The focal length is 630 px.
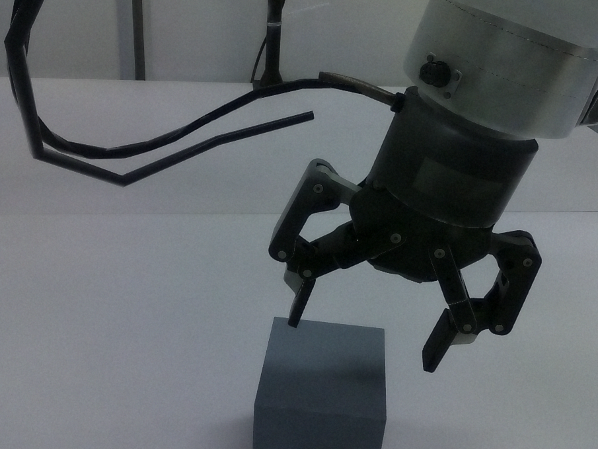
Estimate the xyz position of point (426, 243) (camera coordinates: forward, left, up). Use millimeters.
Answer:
(355, -72, -11)

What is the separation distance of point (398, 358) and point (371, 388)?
17.3cm

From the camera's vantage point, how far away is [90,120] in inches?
41.86

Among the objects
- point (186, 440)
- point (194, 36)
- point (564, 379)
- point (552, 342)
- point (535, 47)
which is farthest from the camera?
point (194, 36)

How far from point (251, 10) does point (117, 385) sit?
947mm

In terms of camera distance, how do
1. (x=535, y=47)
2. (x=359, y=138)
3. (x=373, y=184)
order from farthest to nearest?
(x=359, y=138) > (x=373, y=184) > (x=535, y=47)

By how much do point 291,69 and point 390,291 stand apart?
0.800m

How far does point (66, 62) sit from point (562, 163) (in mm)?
949

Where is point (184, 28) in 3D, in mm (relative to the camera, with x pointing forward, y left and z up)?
(1277, 229, 393)

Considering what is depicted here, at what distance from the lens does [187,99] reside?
1.198 m

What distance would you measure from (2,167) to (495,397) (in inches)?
27.83

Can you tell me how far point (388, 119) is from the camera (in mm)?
1163

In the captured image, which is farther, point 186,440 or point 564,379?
point 564,379

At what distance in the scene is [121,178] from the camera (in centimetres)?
26.5

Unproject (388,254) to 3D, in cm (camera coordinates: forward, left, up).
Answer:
(36.1, -5.1, -1.7)

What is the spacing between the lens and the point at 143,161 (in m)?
0.922

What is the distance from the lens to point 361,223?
1.158 ft

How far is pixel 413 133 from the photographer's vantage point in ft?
1.025

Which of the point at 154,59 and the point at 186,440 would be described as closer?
the point at 186,440

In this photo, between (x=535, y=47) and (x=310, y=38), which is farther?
(x=310, y=38)

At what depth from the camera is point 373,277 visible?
2.236 feet

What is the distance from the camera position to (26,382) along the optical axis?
0.513m

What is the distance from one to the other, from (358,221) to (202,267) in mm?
357
